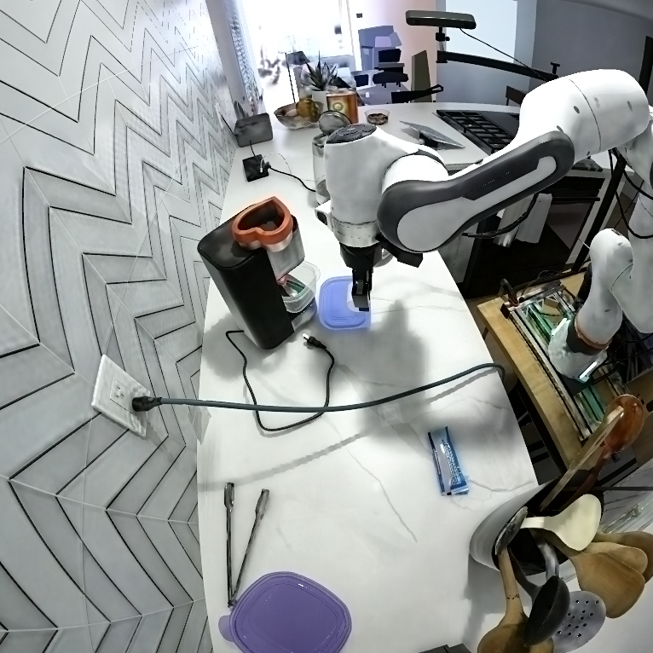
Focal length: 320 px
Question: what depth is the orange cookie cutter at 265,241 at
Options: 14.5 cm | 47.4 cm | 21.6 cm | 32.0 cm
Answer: 47.4 cm

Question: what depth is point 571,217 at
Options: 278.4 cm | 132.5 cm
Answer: 132.5 cm

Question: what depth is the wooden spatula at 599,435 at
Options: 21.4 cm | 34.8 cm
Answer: 21.4 cm

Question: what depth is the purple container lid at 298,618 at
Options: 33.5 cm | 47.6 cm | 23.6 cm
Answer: 33.5 cm

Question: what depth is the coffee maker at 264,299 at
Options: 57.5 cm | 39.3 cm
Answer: 57.5 cm

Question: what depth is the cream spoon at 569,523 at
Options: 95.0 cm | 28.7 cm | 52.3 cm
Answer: 28.7 cm

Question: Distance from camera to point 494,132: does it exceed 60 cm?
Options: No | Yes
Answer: Yes

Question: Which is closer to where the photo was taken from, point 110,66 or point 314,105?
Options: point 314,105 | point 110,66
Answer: point 110,66

